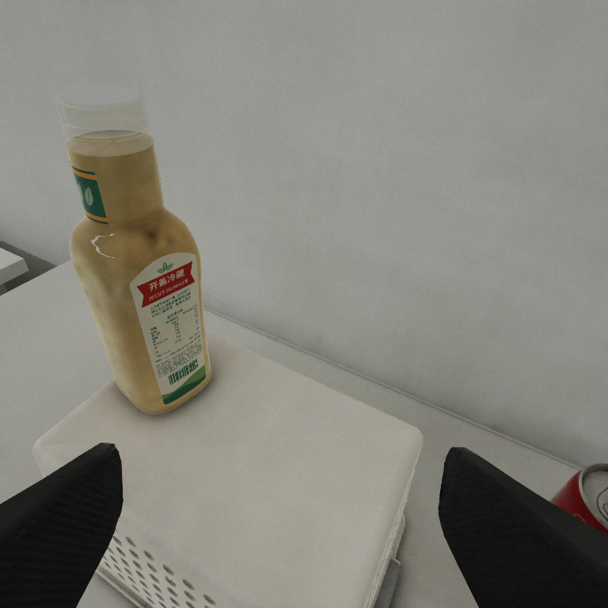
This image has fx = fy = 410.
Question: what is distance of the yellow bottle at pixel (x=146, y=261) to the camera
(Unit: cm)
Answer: The yellow bottle at pixel (x=146, y=261) sits about 22 centimetres away.

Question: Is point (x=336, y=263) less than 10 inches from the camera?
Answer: no

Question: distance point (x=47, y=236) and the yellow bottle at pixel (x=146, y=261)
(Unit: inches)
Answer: Best guess: 25 inches.

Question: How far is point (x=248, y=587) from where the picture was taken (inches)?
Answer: Around 8 inches.

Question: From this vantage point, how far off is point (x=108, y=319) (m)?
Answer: Around 0.24 metres.

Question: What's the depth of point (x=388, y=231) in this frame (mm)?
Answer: Roughly 396 millimetres.

